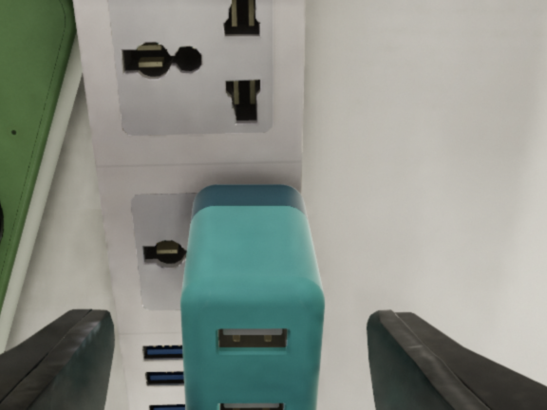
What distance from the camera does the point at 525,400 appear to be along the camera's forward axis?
0.089 meters

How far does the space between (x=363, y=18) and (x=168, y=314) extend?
0.307ft

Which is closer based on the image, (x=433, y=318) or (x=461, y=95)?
(x=461, y=95)

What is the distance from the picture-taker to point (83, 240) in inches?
7.67

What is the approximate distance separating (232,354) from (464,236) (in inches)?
4.23

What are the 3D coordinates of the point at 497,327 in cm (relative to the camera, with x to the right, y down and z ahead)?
(7.4, 4.1, 21.8)

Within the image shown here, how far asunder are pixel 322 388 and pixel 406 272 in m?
0.054

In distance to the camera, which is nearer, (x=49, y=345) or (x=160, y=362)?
(x=49, y=345)

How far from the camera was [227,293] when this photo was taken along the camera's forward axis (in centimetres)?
11.4

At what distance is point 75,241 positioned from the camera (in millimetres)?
195

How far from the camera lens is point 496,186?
19.4cm

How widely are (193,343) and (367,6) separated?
0.327 feet

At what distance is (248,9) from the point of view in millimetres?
144

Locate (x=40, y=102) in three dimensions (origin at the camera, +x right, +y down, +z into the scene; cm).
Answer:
(-5.3, -2.3, 14.4)

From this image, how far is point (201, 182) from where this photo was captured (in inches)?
6.05

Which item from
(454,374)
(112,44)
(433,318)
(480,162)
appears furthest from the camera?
(433,318)

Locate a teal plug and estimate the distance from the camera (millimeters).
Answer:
(279, 294), 114 millimeters

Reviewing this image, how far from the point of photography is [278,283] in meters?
0.115
